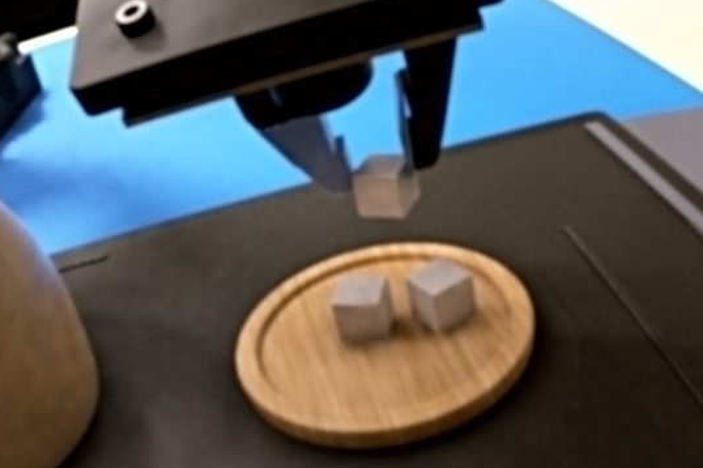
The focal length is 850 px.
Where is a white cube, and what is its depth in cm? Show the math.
Pixel: (354, 302)
Opposite edges: (362, 276), (362, 341)
Apparent size = 341 − 276 = 65 px
Real size ≈ 1.3 cm
Depth = focal length × real size / apparent size = 850 × 1.3 / 65 = 17.0 cm
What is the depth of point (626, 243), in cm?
18.9
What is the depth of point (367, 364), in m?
0.17
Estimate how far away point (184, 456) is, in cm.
16.1
